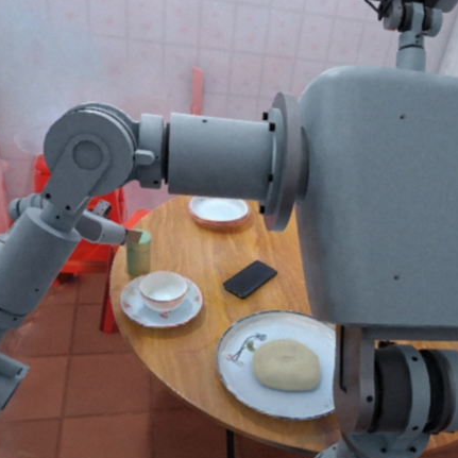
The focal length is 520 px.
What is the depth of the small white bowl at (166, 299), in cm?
130.0
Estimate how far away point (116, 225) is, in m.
1.110
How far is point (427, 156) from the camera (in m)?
0.584
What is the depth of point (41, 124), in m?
2.299
